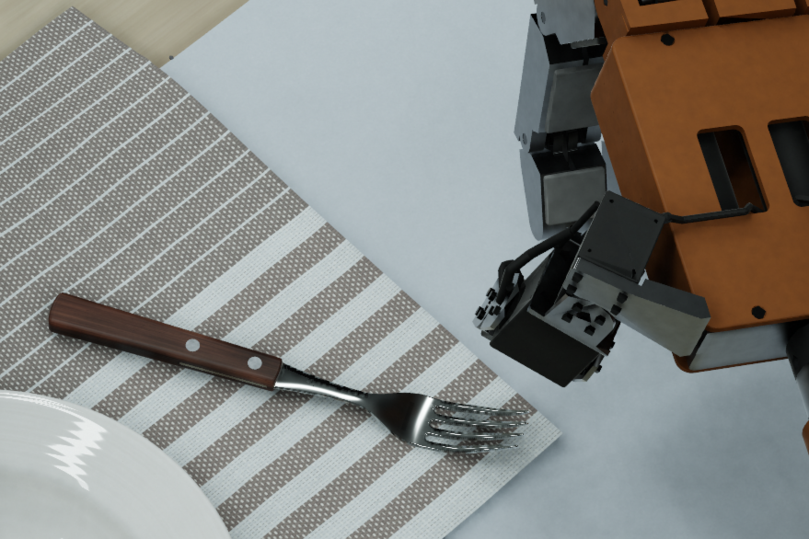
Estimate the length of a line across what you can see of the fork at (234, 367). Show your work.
Actual size ≈ 19.7 cm
Opposite edges: (47, 320), (510, 438)
Apparent size = √((510 − 47)² + (438 − 320)²) = 478 px
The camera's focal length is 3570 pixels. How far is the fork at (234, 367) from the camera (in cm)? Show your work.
Distance from the camera = focal length × actual size / apparent size = 3570 × 19.7 / 478 = 147.1 cm
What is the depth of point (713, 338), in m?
1.27
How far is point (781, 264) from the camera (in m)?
1.28
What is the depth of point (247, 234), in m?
1.51
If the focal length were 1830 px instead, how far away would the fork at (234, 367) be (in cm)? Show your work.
Distance from the camera = focal length × actual size / apparent size = 1830 × 19.7 / 478 = 75.4 cm
